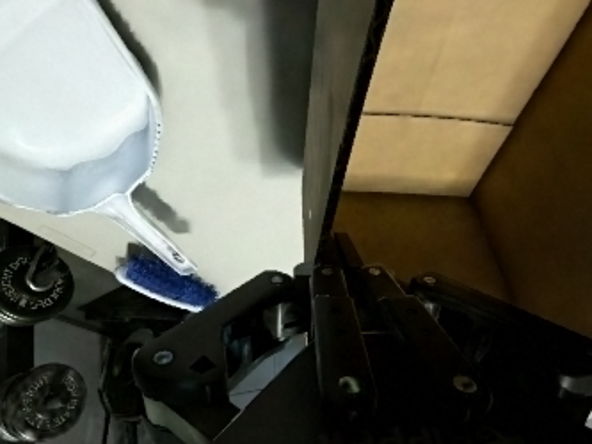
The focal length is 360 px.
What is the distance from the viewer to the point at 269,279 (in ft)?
0.39

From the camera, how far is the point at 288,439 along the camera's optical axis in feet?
0.22

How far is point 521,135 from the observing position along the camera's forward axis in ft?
1.06

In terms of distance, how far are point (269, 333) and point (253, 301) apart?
22 millimetres

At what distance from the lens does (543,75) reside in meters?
0.30

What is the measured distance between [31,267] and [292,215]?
1.881 feet

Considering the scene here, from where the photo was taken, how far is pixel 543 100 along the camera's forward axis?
11.90 inches

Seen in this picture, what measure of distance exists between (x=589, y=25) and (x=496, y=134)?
0.10m

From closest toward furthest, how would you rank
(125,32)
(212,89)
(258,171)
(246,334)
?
(246,334) → (125,32) → (212,89) → (258,171)

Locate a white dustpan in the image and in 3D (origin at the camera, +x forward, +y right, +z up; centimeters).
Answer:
(20, 96), at (33.8, -25.5, 11.3)

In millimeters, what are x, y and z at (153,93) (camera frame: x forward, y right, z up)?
(290, -113, 98)

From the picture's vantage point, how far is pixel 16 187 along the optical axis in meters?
0.38

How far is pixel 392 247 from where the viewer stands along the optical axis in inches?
13.47

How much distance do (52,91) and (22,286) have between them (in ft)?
1.77

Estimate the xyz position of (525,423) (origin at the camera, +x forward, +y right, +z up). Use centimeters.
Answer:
(7.4, 4.9, -4.4)

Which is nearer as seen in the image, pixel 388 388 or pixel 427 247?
pixel 388 388

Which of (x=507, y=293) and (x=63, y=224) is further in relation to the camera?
(x=63, y=224)

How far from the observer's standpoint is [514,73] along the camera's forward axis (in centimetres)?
30.1
